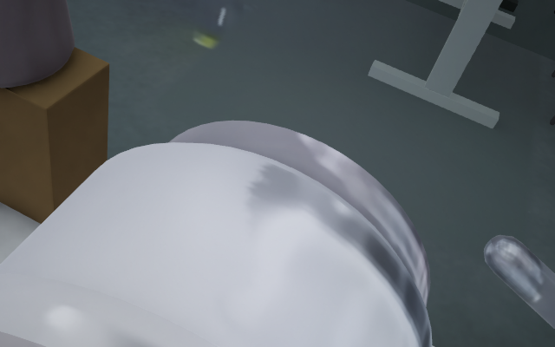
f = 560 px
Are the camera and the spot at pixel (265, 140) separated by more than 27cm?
No

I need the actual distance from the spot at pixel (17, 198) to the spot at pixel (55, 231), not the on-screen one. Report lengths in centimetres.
29.1cm

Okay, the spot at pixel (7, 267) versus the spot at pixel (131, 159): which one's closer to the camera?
The spot at pixel (7, 267)

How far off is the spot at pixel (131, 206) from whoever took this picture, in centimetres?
12.0cm

